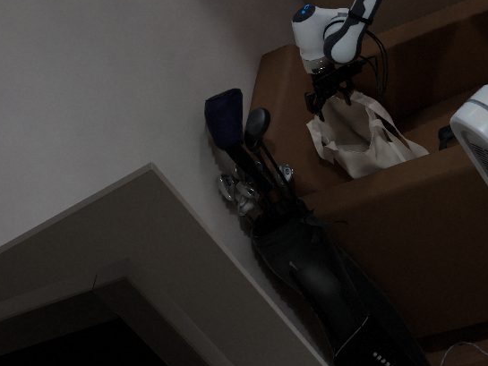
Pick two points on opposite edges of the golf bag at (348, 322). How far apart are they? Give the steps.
True size ≈ 21.8 cm
Edges: (326, 337), (387, 297)
Size in the image = √((387 − 326)² + (337 − 297)²) = 73 px
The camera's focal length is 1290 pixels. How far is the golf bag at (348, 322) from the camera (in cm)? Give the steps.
Distance = focal length × true size / size in the image = 1290 × 21.8 / 73 = 385.2 cm
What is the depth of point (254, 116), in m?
3.544
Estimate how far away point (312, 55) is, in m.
3.514
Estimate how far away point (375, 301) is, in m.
3.737
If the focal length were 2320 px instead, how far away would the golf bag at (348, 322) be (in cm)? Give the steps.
Distance = focal length × true size / size in the image = 2320 × 21.8 / 73 = 692.8 cm
